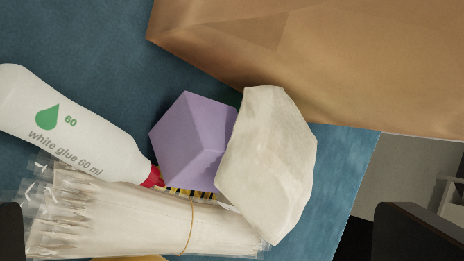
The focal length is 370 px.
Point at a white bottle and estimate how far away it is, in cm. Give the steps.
Pixel: (39, 114)
Edges: (51, 153), (76, 103)
Span in pixels = sqrt((76 - 51)^2 + (153 - 103)^2) = 56 px
Actual span: about 3.4 cm
Distance = focal length * actual span / span in pixels = 370 * 3.4 / 56 = 22.5 cm
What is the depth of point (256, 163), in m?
0.273
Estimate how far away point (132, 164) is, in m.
0.249
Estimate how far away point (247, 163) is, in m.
0.266
